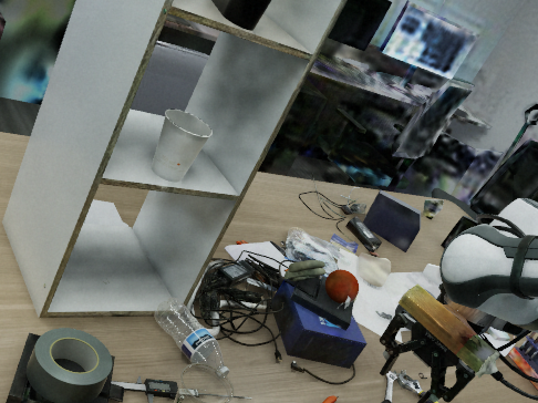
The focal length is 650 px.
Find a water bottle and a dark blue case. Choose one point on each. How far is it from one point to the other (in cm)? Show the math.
Water bottle: at (179, 330), depth: about 127.6 cm
Dark blue case: at (403, 228), depth: about 225.3 cm
Gap across the image: about 69.5 cm
Depth gap = 225.3 - 127.6 = 97.7 cm
Straight-line distance = sqrt(gap across the image^2 + depth gap^2) = sqrt(69.5^2 + 97.7^2) = 119.9 cm
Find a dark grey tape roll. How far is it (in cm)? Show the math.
Position in the image: (88, 357)
Edge pixels: (32, 352), (106, 381)
Apparent size = sqrt((106 - 32)^2 + (381 - 352)^2) = 79 px
True size: about 12.5 cm
Depth = focal length * true size / apparent size = 650 * 12.5 / 79 = 102.8 cm
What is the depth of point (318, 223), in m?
2.139
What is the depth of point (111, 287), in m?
1.337
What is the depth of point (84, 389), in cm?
101.9
